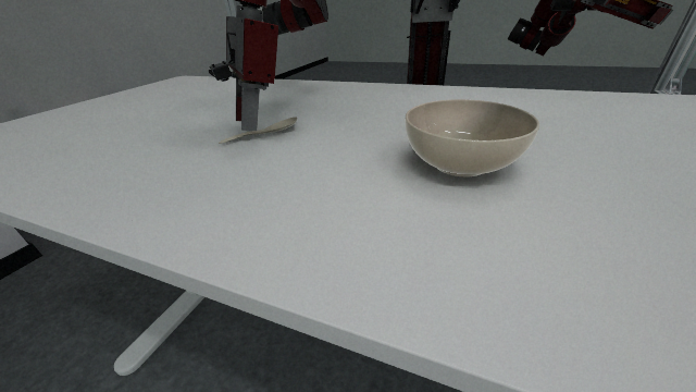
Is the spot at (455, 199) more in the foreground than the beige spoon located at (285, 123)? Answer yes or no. yes
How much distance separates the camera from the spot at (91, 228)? 12.4 inches
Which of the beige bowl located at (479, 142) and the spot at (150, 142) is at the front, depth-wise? the beige bowl located at (479, 142)
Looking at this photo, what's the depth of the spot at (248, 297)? 9.1 inches
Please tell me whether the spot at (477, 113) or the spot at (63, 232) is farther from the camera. the spot at (477, 113)
